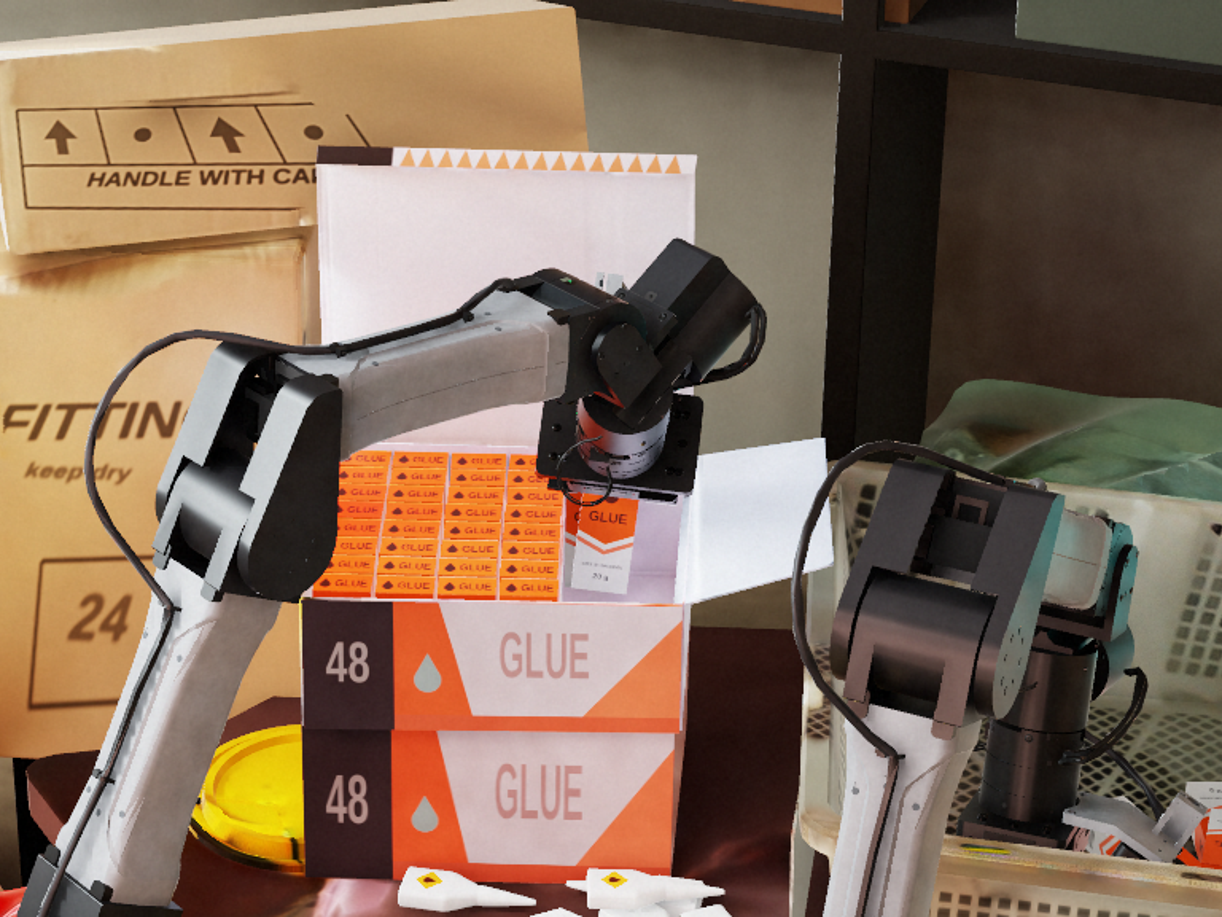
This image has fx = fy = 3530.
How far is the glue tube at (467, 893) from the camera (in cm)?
228.4
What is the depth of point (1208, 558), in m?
2.471
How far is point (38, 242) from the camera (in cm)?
236.1
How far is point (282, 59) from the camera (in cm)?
236.8
